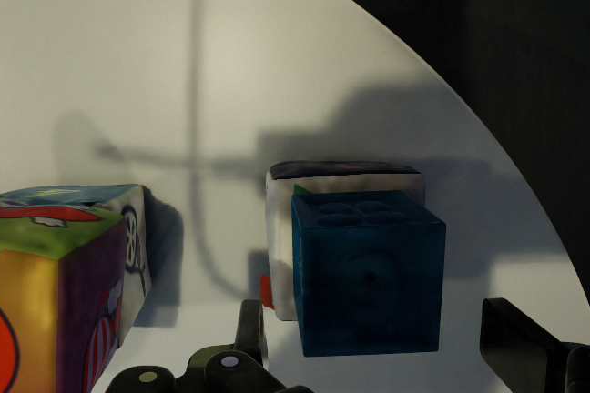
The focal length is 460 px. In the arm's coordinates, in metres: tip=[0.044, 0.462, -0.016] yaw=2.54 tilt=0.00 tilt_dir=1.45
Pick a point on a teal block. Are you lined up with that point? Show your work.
Teal block: pixel (397, 246)
Where the gripper would land: (358, 296)
Offset right in the picture ≈ 0.014 m
Offset up in the picture ≈ 0.020 m
Picture right, in the arm's axes = (cos(yaw), sin(yaw)) = (cos(2.54), sin(2.54)) = (-0.824, 0.566)
Picture up, in the arm's axes = (-sin(yaw), cos(yaw)) = (-0.566, -0.824)
Move = offset right × picture right + offset up × picture up = 0.014 × (-0.824, 0.566) + 0.020 × (-0.566, -0.824) = (-0.023, -0.009) m
Target = tip + move = (0.044, 0.462) + (-0.023, -0.009) = (0.021, 0.453) m
Length of the move = √((-0.023)² + (-0.009)²) = 0.025 m
Lined up (within 0.02 m)? 0.025 ≥ 0.02, so no
